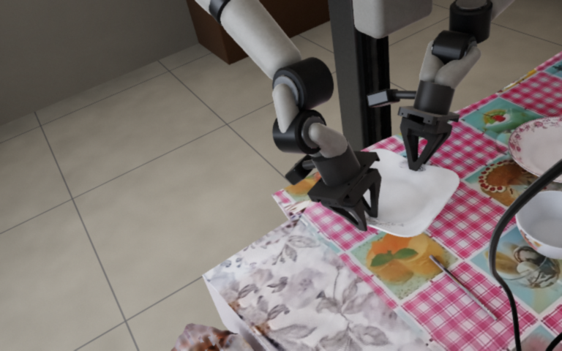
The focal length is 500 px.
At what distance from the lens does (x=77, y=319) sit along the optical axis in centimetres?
171.1

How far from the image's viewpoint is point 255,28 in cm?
64.9

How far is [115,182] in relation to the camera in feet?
7.451

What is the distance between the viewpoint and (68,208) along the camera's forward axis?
2.184 meters

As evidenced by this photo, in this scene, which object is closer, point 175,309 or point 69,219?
point 175,309

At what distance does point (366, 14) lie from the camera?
1.052 metres

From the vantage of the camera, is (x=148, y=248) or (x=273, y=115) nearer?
(x=148, y=248)

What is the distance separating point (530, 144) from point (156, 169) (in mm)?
1744

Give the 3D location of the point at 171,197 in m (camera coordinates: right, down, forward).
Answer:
(-0.468, 0.095, 2.120)

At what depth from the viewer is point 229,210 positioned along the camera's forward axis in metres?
1.995

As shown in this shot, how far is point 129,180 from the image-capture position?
2.265 meters

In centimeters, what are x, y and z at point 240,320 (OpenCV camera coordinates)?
(-6.0, 21.5, 73.3)

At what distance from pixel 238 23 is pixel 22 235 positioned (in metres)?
1.835

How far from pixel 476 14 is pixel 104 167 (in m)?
1.997

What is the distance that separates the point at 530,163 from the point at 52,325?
1.584m

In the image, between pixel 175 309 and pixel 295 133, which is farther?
pixel 175 309

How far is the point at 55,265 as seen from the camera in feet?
6.336

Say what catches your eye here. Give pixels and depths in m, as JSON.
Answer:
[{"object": "thin grey rod", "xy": [453, 278], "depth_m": 0.704}, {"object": "black cable", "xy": [506, 216], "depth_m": 0.244}]
